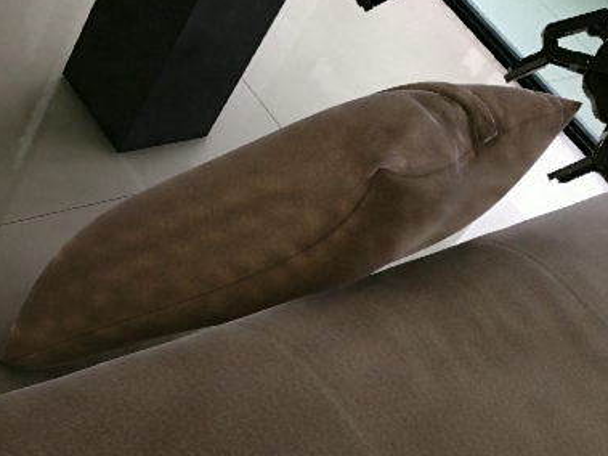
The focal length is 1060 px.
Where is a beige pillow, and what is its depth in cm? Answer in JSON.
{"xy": [389, 204], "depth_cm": 69.9}
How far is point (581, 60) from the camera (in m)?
0.895
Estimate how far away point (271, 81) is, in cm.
155.8
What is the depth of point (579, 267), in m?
0.907
